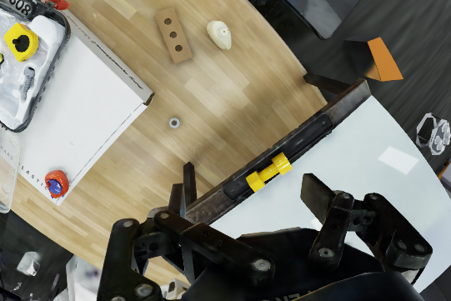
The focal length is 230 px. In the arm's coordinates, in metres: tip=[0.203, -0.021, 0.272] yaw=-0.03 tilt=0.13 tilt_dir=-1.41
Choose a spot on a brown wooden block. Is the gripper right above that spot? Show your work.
Brown wooden block: pixel (175, 57)
Where the gripper would land: (204, 92)
Gap right in the image ≈ -0.053 m
Gap up in the image ≈ 0.081 m
Image right, in the arm's axes = (cos(yaw), sin(yaw)) = (cos(-0.03), sin(-0.03)) = (1.000, -0.030)
Image up, in the arm's axes = (-sin(yaw), cos(yaw)) = (0.030, 1.000)
Move = gap right × image right + gap up × image up = -0.053 × (1.000, -0.030) + 0.081 × (0.030, 1.000) = (-0.051, 0.083) m
Target = tip + move = (0.203, -0.021) + (-0.051, 0.083) = (0.152, 0.062) m
Length of the move = √((-0.051)² + 0.083²) = 0.097 m
Lined up (within 0.02 m)? 0.097 ≥ 0.02, so no
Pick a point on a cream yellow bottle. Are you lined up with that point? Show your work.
Cream yellow bottle: pixel (217, 27)
Where the gripper would land: (204, 92)
Gap right in the image ≈ 0.024 m
Gap up in the image ≈ 0.133 m
Image right, in the arm's axes = (cos(yaw), sin(yaw)) = (cos(-0.03), sin(-0.03)) = (1.000, -0.030)
Image up, in the arm's axes = (-sin(yaw), cos(yaw)) = (0.030, 1.000)
Move = gap right × image right + gap up × image up = 0.024 × (1.000, -0.030) + 0.133 × (0.030, 1.000) = (0.028, 0.132) m
Target = tip + move = (0.203, -0.021) + (0.028, 0.132) = (0.231, 0.111) m
Length of the move = √(0.028² + 0.132²) = 0.135 m
Lined up (within 0.02 m)? 0.135 ≥ 0.02, so no
